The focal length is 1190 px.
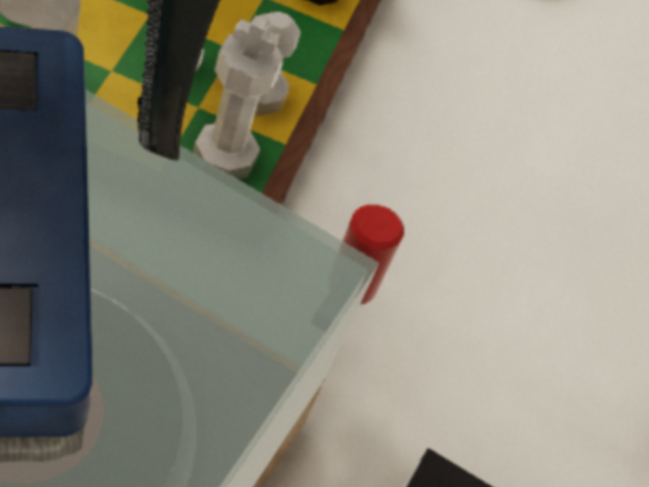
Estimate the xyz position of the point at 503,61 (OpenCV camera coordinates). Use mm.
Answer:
(78, -79, 519)

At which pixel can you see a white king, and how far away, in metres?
[222, 140], 0.419 metres

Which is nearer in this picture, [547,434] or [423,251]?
[547,434]

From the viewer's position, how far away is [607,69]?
1.746ft

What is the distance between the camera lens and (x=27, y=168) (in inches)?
10.80

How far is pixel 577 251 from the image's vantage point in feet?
1.519

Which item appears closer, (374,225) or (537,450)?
(374,225)

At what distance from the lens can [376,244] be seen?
339 mm

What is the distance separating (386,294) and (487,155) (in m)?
0.088

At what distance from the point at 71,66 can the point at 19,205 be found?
0.047 meters

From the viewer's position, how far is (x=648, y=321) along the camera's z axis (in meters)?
0.450

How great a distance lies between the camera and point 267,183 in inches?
17.02

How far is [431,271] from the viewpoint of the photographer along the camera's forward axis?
17.32 inches

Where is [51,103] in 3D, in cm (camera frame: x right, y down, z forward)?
(-6.7, -3.4, 28.8)

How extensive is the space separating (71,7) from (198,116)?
0.065m

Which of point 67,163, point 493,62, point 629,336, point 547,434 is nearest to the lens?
point 67,163

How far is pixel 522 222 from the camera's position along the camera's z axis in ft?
1.526

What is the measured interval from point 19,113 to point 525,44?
0.985 ft
